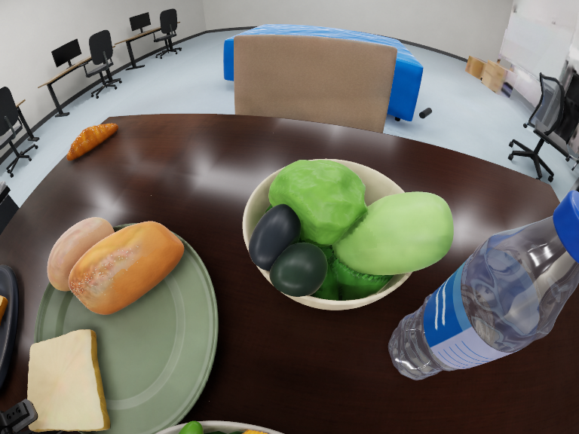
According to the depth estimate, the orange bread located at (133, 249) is 20.2 cm from the camera.
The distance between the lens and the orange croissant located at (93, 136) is 43.6 cm.
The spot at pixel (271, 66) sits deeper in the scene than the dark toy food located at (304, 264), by 54.1 cm.
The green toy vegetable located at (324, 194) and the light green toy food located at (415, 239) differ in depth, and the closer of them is the light green toy food.
